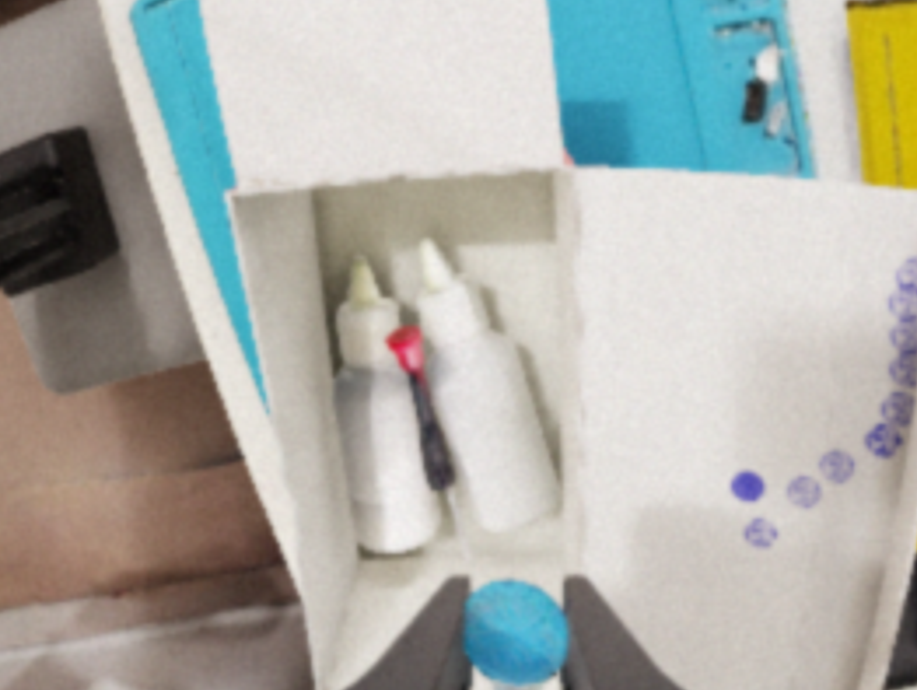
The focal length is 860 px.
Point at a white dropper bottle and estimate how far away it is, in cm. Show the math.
Position in the image: (523, 492)
Endpoints: (465, 347), (524, 526)
Span in the image = √((524 - 465)² + (526 - 347)²) = 188 px
Real span ≈ 7.1 cm
Distance from the camera = focal length × real span / span in the image = 860 × 7.1 / 188 = 32.5 cm
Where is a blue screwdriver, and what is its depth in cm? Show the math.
Position in the image: (498, 621)
Endpoints: (473, 663), (563, 663)
Span in the image = 563 - 473 = 90 px
Real span ≈ 1.1 cm
Distance from the camera = focal length × real span / span in the image = 860 × 1.1 / 90 = 10.5 cm
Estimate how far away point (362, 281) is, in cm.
29.7
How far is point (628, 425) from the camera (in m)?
0.23
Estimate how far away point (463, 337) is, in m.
0.30
